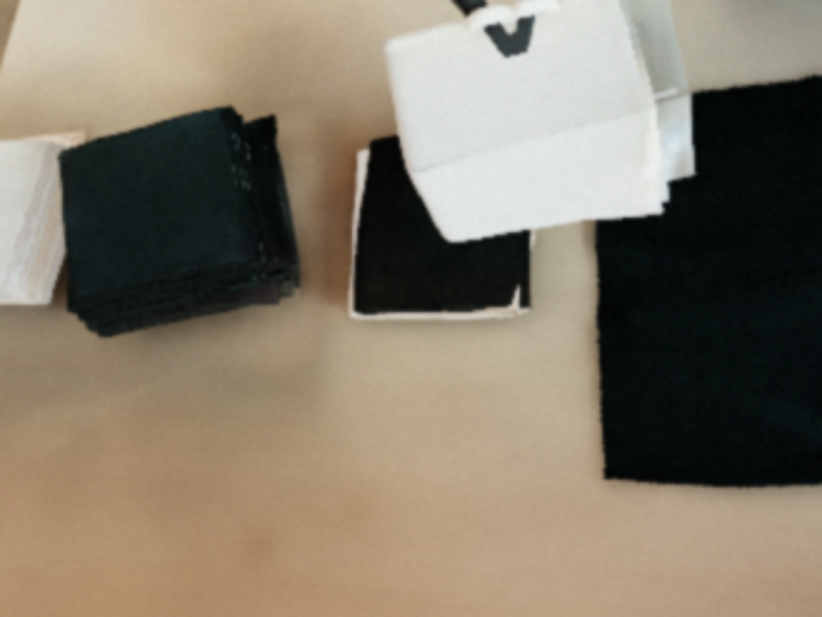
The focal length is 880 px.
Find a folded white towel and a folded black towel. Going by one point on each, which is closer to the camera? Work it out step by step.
Folded white towel: at (533, 108), depth: about 52.4 cm
Folded black towel: at (193, 208), depth: about 68.6 cm
Depths: 52.4 < 68.6
Answer: folded white towel
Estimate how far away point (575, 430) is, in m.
0.630
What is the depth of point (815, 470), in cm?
57.4
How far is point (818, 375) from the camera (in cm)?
59.6
